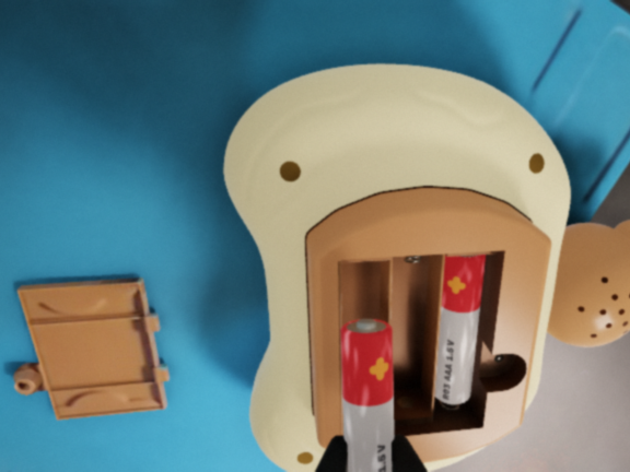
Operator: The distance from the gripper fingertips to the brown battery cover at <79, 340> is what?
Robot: 103mm
